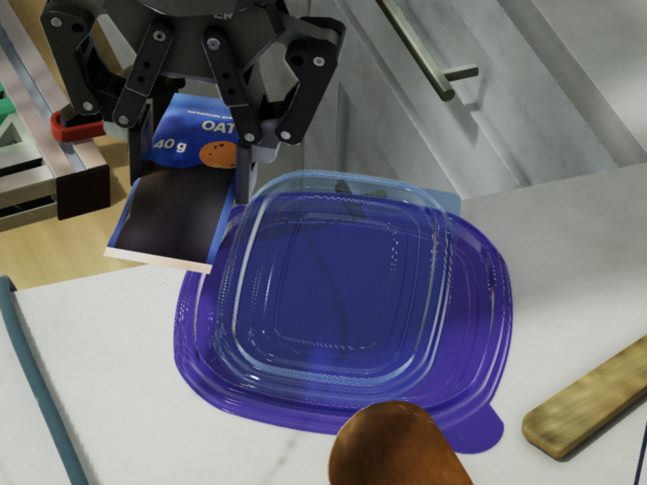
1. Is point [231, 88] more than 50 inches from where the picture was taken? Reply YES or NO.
NO
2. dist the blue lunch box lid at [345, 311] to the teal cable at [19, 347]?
6.7 inches
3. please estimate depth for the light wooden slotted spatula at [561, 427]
41.1 inches
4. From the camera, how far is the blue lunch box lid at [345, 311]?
43.1 inches
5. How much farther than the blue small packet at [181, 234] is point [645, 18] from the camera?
12.5 inches
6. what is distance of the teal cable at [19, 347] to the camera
40.8 inches
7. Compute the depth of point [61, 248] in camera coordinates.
56.0 inches
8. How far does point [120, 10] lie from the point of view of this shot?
37.8 inches
